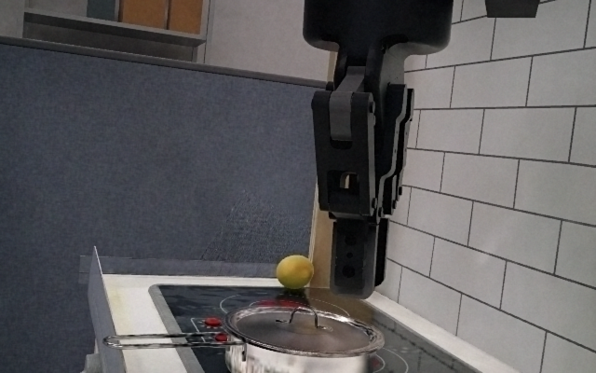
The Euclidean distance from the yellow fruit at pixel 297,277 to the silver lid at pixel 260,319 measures 20 centimetres.
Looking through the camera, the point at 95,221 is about 75 centimetres away.
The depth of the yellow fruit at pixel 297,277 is 60 centimetres.
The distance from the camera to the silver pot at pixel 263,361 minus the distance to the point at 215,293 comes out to -22 centimetres.
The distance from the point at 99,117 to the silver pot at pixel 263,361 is 48 centimetres.
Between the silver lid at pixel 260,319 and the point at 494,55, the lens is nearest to the silver lid at pixel 260,319.
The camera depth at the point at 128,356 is 41 centimetres.
